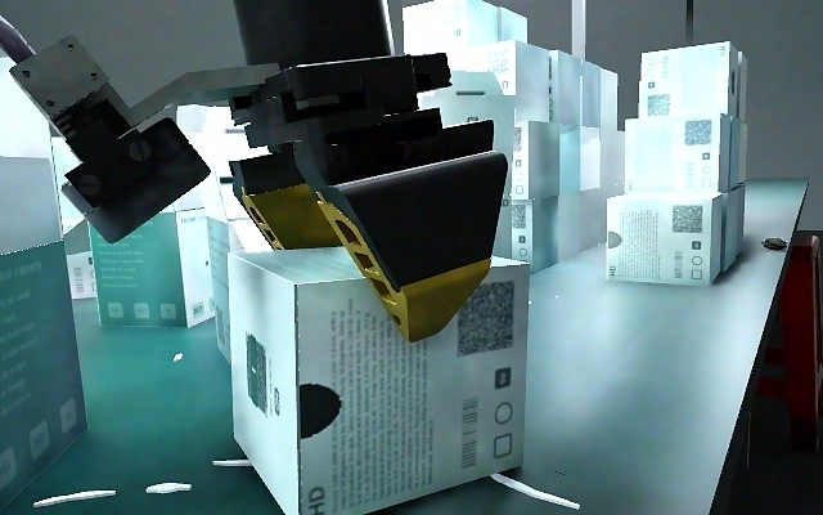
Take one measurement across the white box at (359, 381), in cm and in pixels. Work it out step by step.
Real span ~ 12.6 cm
Edge pixels: (231, 381), (525, 381)
Span in the image = 525 - 231 = 294 px
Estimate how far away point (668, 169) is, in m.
0.677
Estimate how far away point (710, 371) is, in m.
0.354
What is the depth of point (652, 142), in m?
0.682
